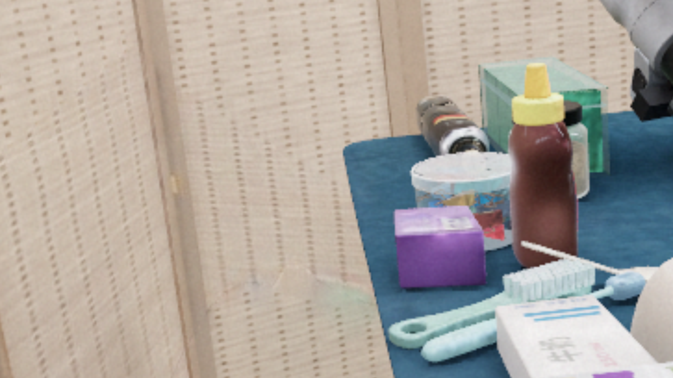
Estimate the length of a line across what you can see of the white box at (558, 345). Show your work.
True span: about 7.4 cm
Edge pixels: (510, 375), (609, 314)
Apparent span = sqrt((609 - 510)^2 + (375 - 314)^2) = 116 px
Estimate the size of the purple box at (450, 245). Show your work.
True span: about 6.8 cm
Edge pixels: (397, 249), (483, 244)
Apparent span = sqrt((483 - 397)^2 + (249 - 244)^2) = 86 px
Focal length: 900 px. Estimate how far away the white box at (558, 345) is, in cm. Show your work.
Depth = focal length * true span / apparent span = 900 * 7.4 / 116 = 57.4 cm
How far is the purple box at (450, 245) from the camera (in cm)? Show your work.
Depth = focal length * true span / apparent span = 900 * 6.8 / 86 = 71.2 cm
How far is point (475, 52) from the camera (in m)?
1.626
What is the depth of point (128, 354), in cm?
136.4
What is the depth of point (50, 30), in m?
1.199
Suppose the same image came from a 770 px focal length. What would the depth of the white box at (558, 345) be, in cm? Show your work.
Depth = focal length * true span / apparent span = 770 * 7.4 / 116 = 49.1 cm
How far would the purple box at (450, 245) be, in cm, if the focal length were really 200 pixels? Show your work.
Depth = focal length * true span / apparent span = 200 * 6.8 / 86 = 15.8 cm
